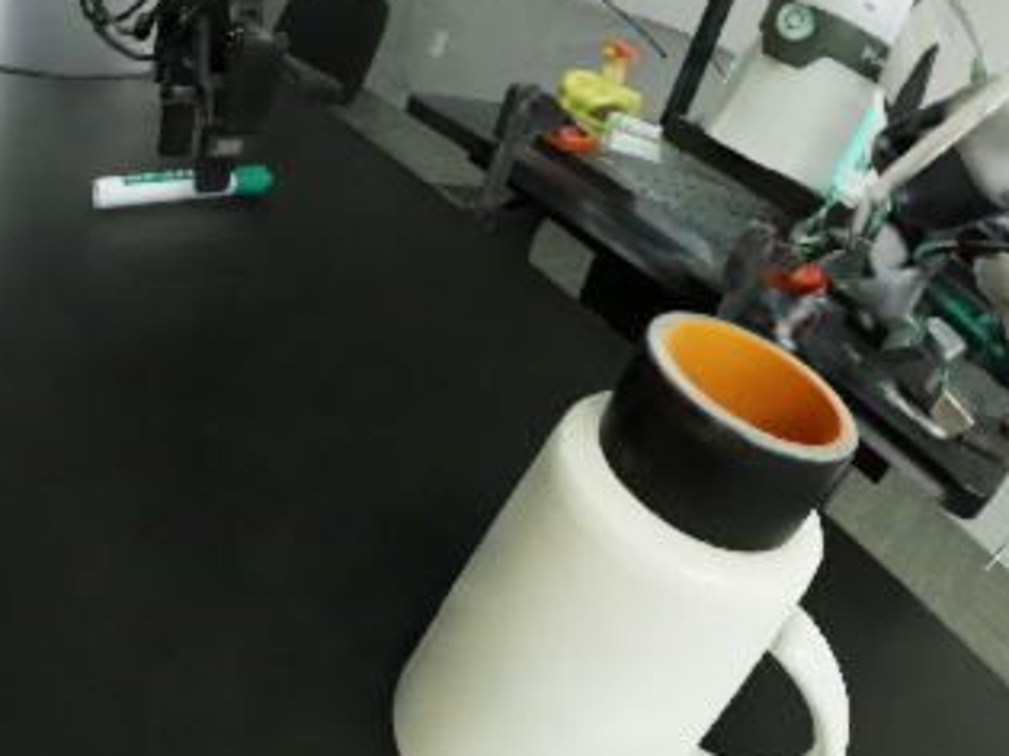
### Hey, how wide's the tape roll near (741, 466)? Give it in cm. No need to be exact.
4 centimetres

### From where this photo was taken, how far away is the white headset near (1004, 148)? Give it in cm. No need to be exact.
32 centimetres

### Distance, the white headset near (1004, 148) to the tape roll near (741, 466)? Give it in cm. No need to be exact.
36 centimetres

